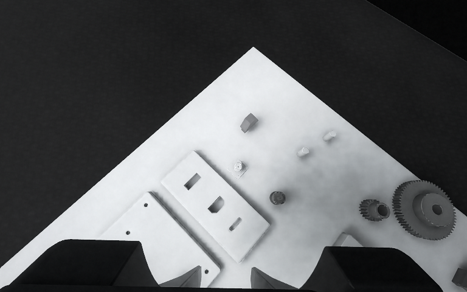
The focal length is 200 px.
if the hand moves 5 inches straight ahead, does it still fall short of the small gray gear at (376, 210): Nope.
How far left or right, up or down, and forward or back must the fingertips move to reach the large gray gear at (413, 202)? Your fingertips get to the large gray gear at (413, 202) if you move the hand 7.9 inches right, 0.1 inches up and 3.0 inches forward.
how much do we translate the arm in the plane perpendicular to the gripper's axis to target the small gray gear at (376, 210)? To point right at the small gray gear at (376, 210), I need to shift 6.0 inches right and 0.1 inches up.
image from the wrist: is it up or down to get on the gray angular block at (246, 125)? In the wrist camera image, pointing straight at the gray angular block at (246, 125) requires the gripper to move up.
